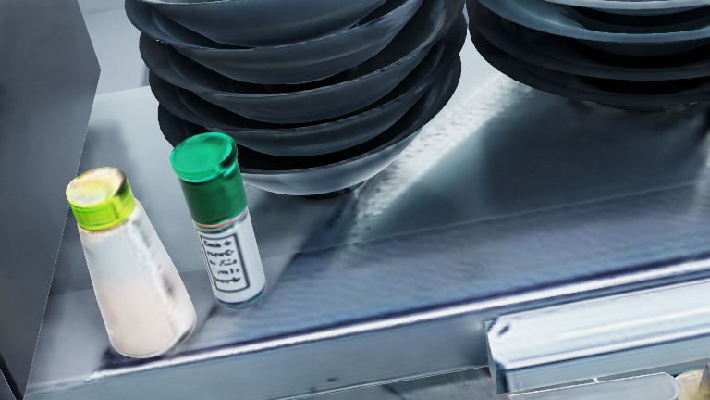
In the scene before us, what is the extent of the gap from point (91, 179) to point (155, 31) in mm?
82

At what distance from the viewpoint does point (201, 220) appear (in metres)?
0.452

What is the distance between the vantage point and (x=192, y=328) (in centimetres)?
47.4

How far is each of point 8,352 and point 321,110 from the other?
6.90 inches

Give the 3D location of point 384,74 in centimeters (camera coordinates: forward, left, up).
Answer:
(46.3, -1.3, 5.8)

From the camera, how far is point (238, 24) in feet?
1.456

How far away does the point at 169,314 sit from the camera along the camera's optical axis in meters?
0.459

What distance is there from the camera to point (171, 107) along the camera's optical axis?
491 mm

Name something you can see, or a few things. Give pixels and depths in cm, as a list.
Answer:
- green-capped spice shaker (235,257): 46.5 cm
- lime-green-capped bottle (136,279): 44.3 cm

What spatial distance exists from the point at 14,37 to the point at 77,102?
0.316 feet

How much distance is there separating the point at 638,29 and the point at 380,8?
0.143 meters

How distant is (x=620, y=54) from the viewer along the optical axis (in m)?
0.552

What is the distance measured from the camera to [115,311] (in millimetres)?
452

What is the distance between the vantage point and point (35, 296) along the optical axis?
0.467 meters

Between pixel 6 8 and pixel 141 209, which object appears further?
pixel 6 8

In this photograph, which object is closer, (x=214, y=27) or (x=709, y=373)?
(x=214, y=27)

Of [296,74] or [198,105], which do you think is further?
[198,105]

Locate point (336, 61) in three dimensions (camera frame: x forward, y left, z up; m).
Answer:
(0.465, 0.008, 0.064)
